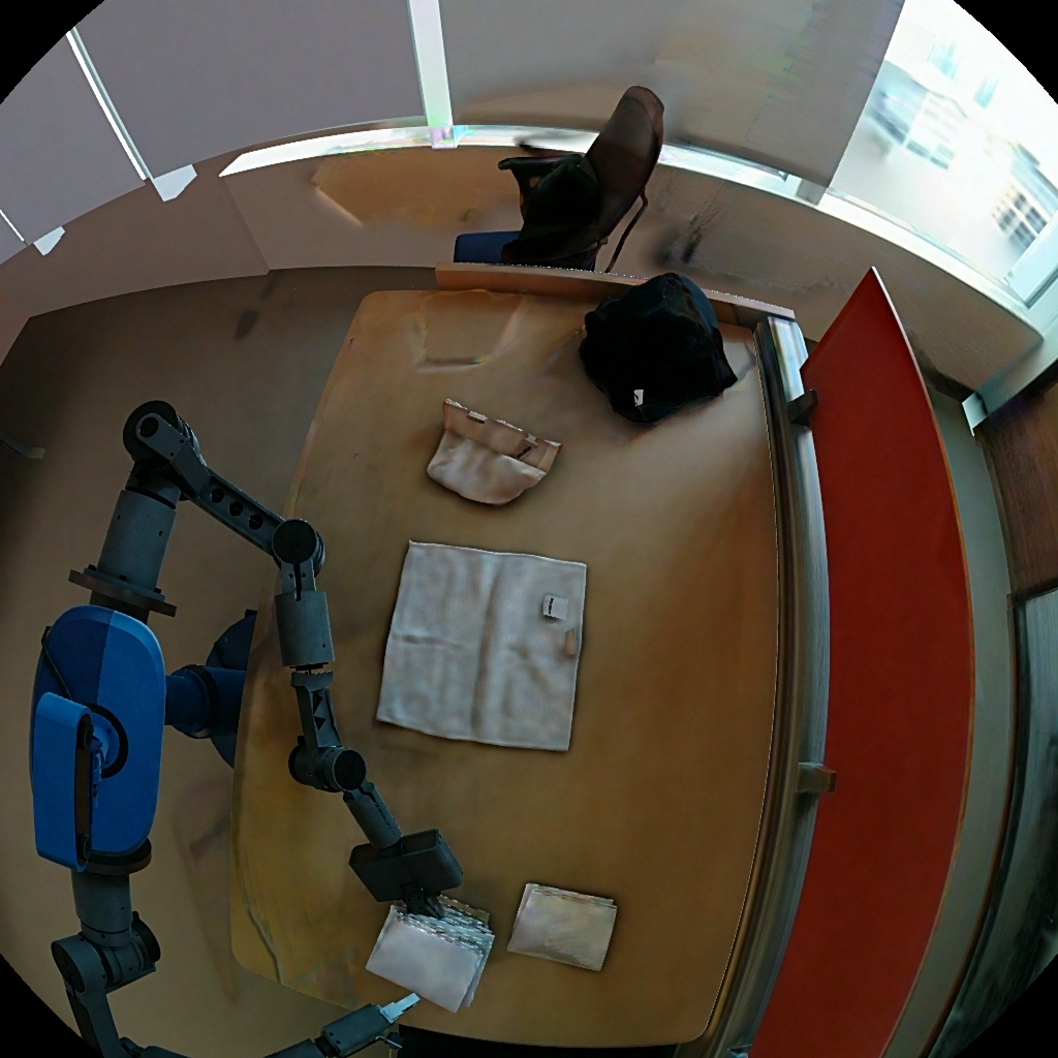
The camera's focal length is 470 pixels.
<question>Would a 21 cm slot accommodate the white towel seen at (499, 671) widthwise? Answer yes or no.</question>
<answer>No</answer>
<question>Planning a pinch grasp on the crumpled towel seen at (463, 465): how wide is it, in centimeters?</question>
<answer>Probably around 14.6 cm.</answer>
